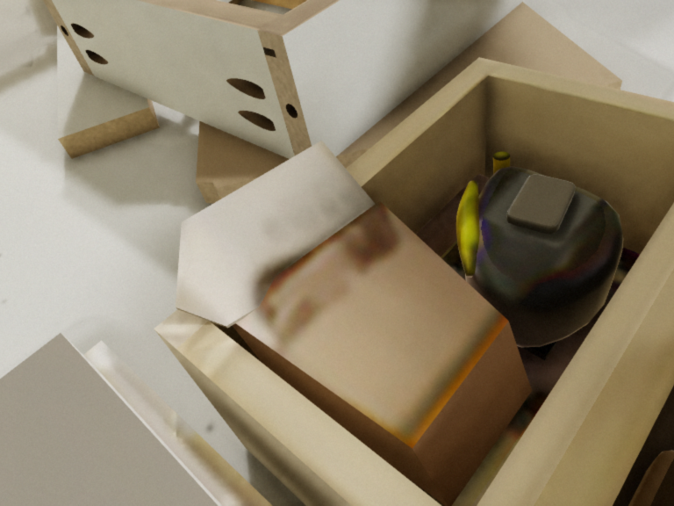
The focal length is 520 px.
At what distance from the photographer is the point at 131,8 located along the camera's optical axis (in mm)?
333

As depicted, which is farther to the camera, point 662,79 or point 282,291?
point 662,79

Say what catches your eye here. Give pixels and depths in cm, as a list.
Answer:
- small cardboard box (312, 270): 16.2 cm

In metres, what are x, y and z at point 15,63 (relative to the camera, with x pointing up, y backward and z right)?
(0.200, -0.559, -0.339)

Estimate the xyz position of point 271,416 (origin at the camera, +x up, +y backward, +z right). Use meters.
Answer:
(-0.041, -0.128, -0.016)

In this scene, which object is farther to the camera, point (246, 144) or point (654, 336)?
point (246, 144)

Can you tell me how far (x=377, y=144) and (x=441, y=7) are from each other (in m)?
0.190

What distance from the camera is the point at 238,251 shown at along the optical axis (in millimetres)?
161

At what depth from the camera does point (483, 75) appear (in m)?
0.217

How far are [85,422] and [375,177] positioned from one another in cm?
11.7

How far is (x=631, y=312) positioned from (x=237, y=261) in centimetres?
11.1

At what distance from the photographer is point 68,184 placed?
38.1cm

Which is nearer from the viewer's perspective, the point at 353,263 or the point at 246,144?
the point at 353,263

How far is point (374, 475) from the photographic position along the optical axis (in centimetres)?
11.4

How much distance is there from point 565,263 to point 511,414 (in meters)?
0.054

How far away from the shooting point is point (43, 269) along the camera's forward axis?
32.1 centimetres

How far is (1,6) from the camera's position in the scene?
70.8 centimetres

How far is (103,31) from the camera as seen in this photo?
38.4 centimetres
